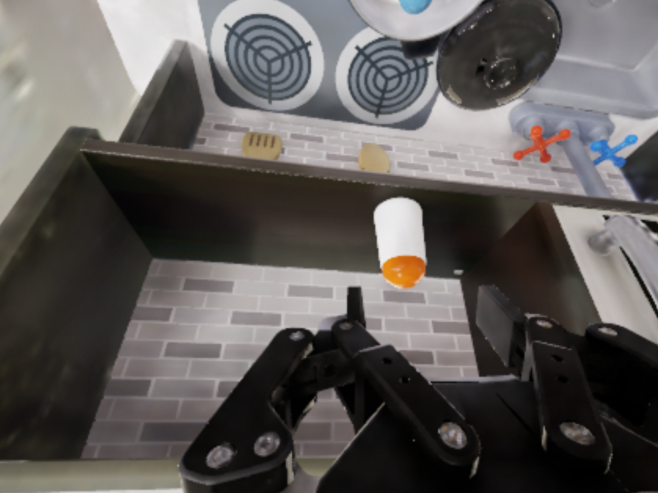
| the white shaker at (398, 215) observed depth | 8.3 in |
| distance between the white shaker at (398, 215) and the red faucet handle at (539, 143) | 10.3 in |
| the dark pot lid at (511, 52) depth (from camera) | 12.3 in |
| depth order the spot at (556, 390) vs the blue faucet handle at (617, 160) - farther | the blue faucet handle at (617, 160) |
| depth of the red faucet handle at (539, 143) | 14.0 in |
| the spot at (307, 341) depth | 4.3 in |
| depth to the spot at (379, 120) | 16.1 in |
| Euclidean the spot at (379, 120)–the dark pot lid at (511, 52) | 6.1 in |
